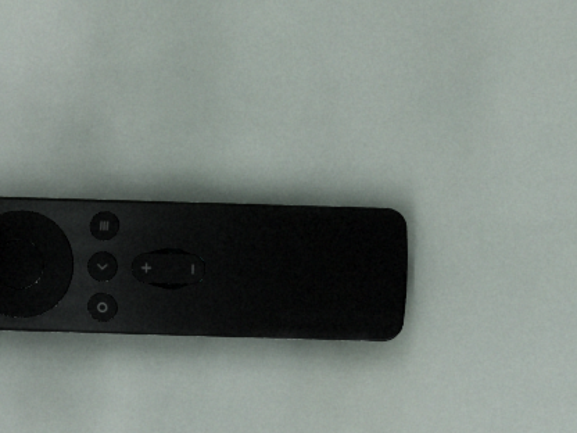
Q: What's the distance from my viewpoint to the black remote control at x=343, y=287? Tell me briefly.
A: 17.0 cm.
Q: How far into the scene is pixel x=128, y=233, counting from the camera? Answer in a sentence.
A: It's 16.7 cm away.
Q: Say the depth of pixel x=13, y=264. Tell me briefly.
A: Close to 16.2 cm.
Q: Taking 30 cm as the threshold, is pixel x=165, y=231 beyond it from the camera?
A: no
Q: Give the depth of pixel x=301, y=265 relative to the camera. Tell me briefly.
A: 17.0 cm from the camera.
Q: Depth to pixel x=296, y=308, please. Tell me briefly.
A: Somewhere near 16.9 cm.
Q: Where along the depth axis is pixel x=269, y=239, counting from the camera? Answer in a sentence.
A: Pixel x=269, y=239 sits about 17.0 cm away.
